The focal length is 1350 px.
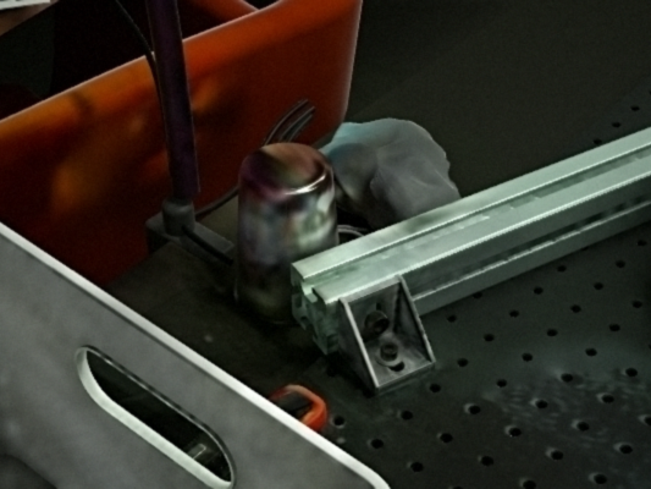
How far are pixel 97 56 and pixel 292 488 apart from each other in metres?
1.074

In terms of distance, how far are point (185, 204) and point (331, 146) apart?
0.099 metres

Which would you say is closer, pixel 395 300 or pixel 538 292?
pixel 395 300

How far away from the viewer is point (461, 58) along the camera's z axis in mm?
1003

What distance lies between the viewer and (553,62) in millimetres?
996

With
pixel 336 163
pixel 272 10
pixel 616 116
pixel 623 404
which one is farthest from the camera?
pixel 272 10

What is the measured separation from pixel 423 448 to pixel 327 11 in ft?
1.514

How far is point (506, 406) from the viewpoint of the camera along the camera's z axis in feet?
2.327

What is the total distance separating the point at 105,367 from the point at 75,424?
10.6cm

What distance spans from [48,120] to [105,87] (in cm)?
4.9

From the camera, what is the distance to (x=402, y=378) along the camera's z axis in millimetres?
720

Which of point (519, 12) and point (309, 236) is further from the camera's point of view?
point (519, 12)

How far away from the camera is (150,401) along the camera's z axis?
73.4 cm

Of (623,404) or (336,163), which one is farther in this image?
(336,163)

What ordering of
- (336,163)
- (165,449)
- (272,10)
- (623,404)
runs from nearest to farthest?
(165,449) → (623,404) → (336,163) → (272,10)

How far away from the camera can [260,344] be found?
0.767 m

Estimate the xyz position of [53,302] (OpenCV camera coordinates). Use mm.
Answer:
(-122, 26, 607)

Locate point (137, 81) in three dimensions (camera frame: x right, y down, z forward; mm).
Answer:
(-134, -116, 961)

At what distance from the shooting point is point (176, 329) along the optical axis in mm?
778

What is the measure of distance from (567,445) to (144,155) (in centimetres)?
44.8

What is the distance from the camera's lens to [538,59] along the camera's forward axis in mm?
1001

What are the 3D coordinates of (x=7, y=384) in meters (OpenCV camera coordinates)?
(-0.160, 0.071, 0.683)

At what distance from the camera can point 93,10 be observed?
4.972ft
